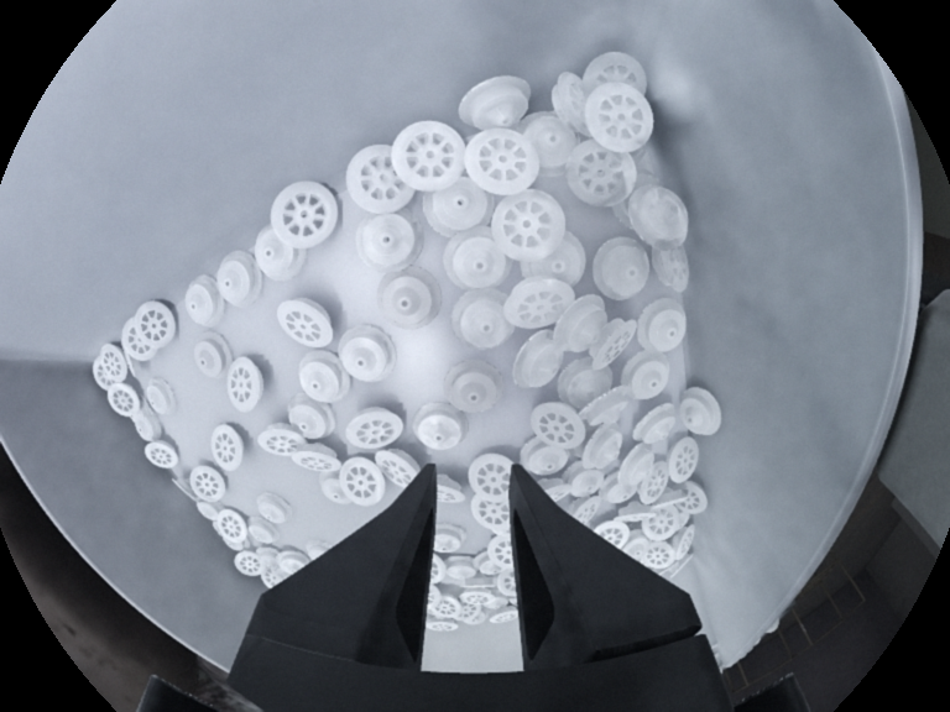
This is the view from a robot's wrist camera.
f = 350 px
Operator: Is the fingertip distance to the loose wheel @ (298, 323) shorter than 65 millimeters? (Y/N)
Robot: N
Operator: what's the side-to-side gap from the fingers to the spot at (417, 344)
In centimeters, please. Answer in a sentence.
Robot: Measured left/right from the fingertips, the spot at (417, 344) sits 2.5 centimeters to the left.
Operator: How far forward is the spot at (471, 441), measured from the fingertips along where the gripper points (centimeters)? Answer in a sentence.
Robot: The approach-axis offset between the TCP and the spot at (471, 441) is 5.7 centimeters.
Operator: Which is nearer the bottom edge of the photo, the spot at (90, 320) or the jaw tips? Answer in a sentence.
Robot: The jaw tips are nearer the bottom of the photo than the spot at (90, 320).
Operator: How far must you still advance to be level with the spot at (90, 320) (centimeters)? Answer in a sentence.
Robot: The remaining forward travel before the fingers are even with the spot at (90, 320) is 2.4 centimeters.
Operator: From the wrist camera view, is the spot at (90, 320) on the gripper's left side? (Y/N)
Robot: Y
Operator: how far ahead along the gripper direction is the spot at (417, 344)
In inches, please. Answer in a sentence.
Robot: Only counting the approach direction, the spot at (417, 344) is forward of the fingertip plane by 2.2 inches.
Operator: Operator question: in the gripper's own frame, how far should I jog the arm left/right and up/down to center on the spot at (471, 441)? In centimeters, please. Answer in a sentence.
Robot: To center the spot at (471, 441) on the tool axis, the gripper moves 0.1 centimeters to the left and 2.8 centimeters down.
